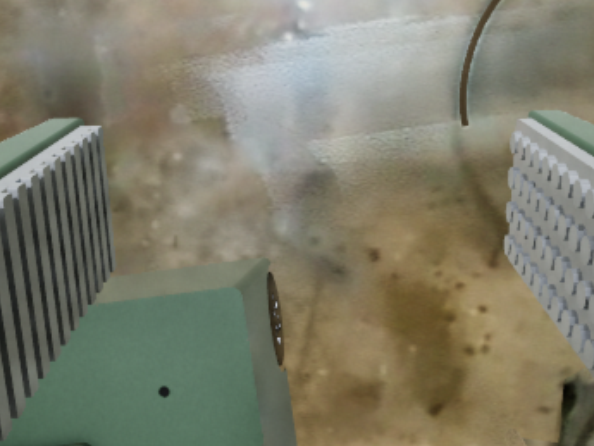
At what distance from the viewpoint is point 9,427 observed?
0.257 ft

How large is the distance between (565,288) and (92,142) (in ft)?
0.21

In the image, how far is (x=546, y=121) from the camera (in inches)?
4.29

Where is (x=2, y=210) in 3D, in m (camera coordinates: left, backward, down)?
(0.028, -0.079, -0.001)

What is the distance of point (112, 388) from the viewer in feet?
2.74

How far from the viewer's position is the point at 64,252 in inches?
3.85

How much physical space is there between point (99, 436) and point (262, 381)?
0.591 ft

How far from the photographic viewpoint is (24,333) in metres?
0.08

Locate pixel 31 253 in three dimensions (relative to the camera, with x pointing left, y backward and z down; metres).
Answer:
(0.028, -0.086, 0.003)

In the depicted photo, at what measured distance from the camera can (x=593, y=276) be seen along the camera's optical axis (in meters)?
0.09

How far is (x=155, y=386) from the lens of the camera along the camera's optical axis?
83.2 centimetres

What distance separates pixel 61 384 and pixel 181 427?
0.439 feet

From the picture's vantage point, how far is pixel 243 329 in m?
0.82

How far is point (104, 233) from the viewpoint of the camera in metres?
0.12

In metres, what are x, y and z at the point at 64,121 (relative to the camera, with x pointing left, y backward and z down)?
(0.033, -0.115, -0.014)

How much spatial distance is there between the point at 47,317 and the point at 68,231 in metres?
0.01
